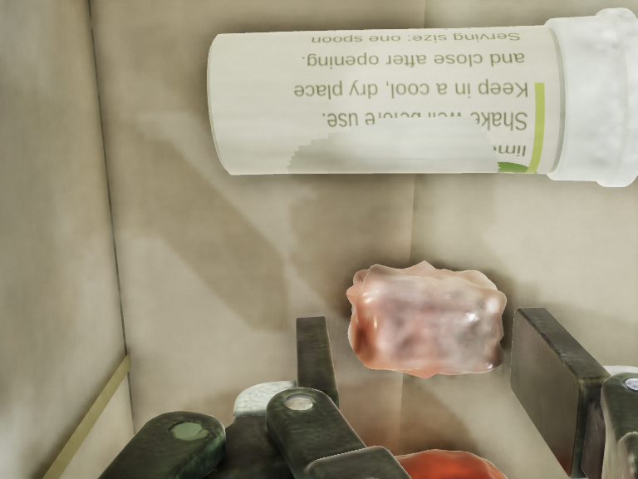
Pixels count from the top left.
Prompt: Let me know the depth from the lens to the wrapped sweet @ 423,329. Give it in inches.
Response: 6.2 inches from the camera.

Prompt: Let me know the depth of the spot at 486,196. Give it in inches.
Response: 6.6 inches from the camera.

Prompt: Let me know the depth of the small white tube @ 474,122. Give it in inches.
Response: 5.2 inches from the camera.

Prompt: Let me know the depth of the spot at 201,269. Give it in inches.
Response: 6.9 inches from the camera.

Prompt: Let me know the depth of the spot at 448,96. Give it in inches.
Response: 5.2 inches from the camera.

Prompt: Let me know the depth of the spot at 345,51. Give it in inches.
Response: 5.4 inches from the camera.

